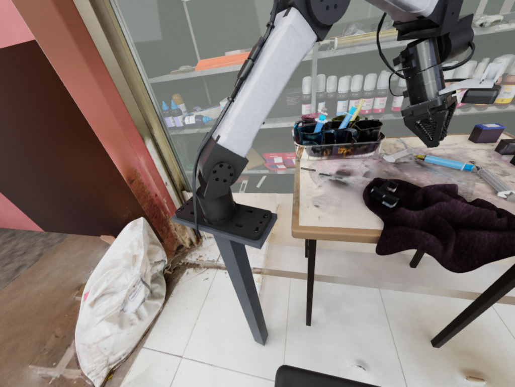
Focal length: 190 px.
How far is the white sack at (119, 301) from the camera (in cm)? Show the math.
Real span ≈ 30.5 cm
Edge pixels: (88, 280), (150, 323)
Span in pixels = √((150 − 88)² + (323 − 280)²) = 75 px
Distance from the camera = focal length × real span ÷ span in pixels = 190 × 30.5 ÷ 75 = 77.3 cm
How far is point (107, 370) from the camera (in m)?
0.713
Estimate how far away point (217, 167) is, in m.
0.293
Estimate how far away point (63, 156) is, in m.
0.998
